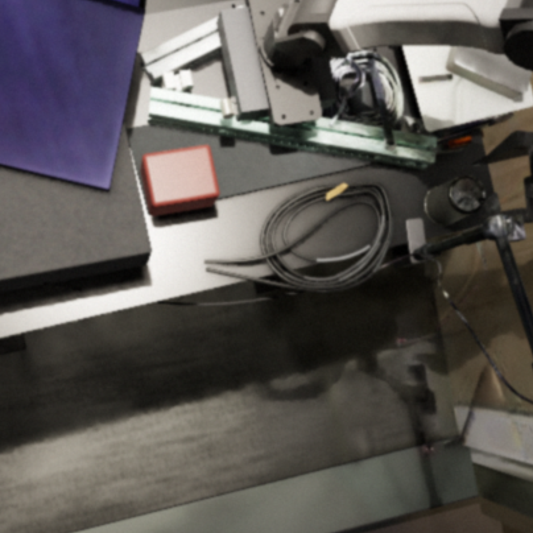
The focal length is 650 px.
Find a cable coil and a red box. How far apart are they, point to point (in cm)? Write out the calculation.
Cable coil: at (358, 189), depth ≈ 100.2 cm
Red box: at (180, 173), depth ≈ 87.8 cm
Gap in the image plane ≈ 26.4 cm
Depth gap = 100.2 - 87.8 = 12.4 cm
Total distance = sqrt(gap in the image plane^2 + depth gap^2) = sqrt(26.4^2 + 12.4^2) = 29.2 cm
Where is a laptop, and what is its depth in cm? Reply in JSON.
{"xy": [13, 8], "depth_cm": 78.4}
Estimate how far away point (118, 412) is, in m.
1.833
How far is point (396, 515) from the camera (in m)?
1.991
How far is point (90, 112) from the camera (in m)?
0.800
